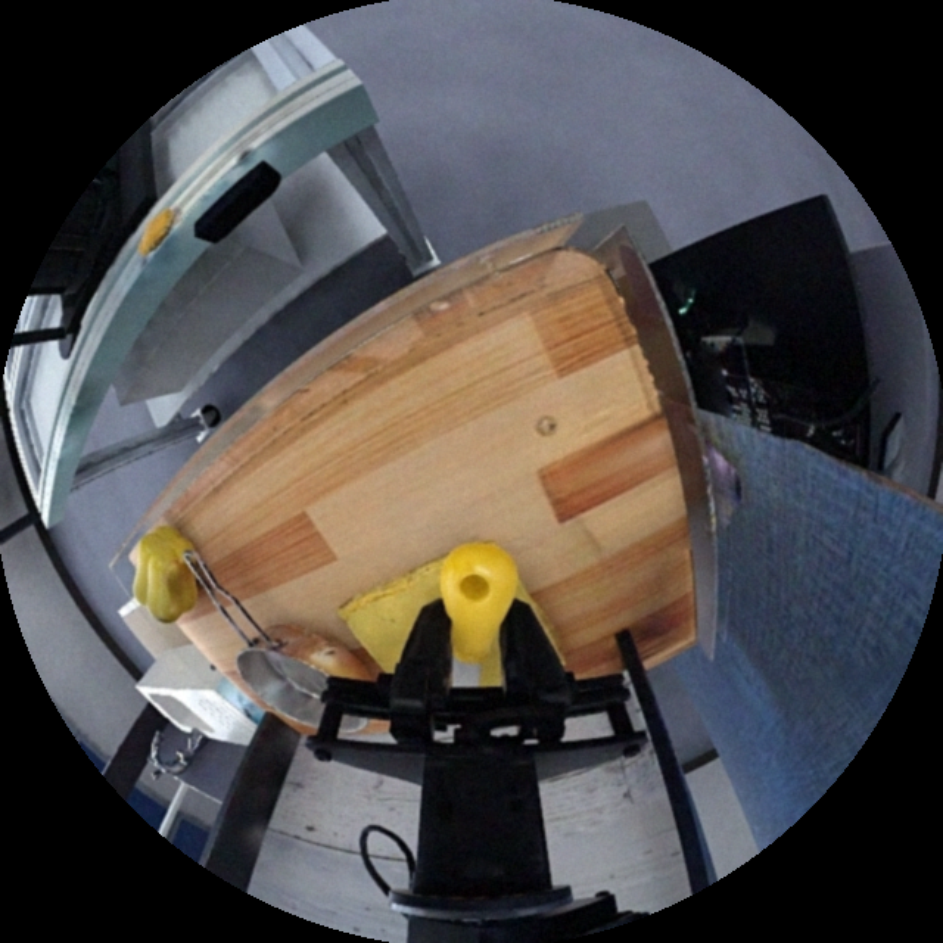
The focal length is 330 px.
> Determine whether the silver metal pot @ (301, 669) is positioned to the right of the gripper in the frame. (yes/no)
No.
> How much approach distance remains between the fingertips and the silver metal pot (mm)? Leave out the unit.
32
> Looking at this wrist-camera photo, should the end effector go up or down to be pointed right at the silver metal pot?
down
